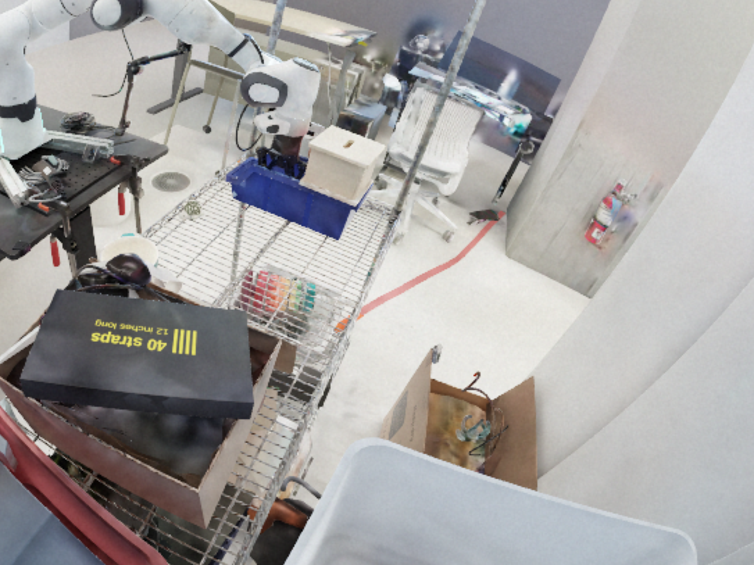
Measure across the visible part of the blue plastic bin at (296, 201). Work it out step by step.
Physical span ≈ 34.1 cm
Edges: (230, 184), (356, 212)
Span in pixels = √((356 - 230)² + (212 - 184)²) = 129 px
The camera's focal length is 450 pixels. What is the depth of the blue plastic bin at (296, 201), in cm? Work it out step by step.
Distance from the camera = focal length · physical span / span in pixels = 450 · 34.1 / 129 = 119.0 cm
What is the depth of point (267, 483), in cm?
103.2
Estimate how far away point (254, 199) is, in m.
1.126
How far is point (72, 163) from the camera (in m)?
1.012
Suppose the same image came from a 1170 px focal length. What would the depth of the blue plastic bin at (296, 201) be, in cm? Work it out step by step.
Distance from the camera = focal length · physical span / span in pixels = 1170 · 34.1 / 129 = 309.3 cm
